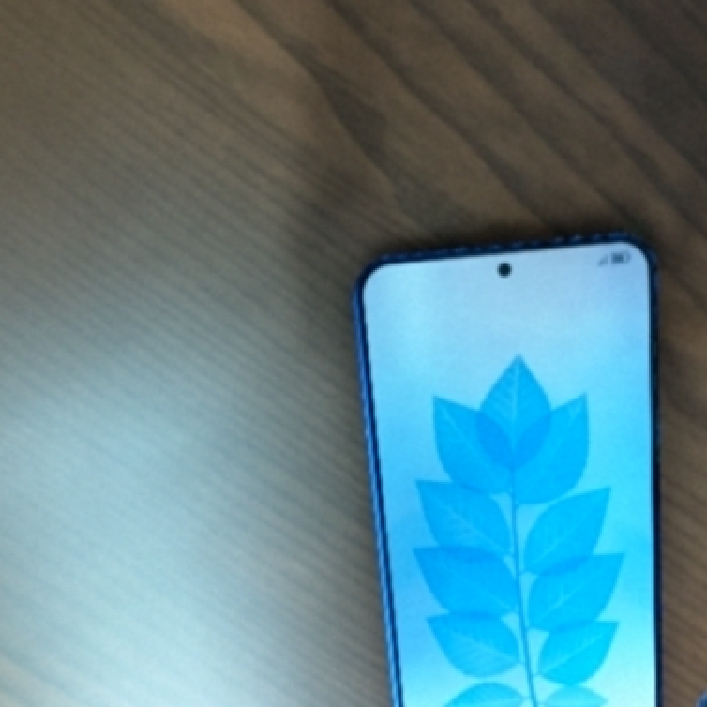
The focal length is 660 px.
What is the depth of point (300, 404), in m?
0.178
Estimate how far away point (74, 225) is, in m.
0.168
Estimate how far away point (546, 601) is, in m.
0.181
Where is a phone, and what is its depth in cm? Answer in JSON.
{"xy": [552, 372], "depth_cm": 16.9}
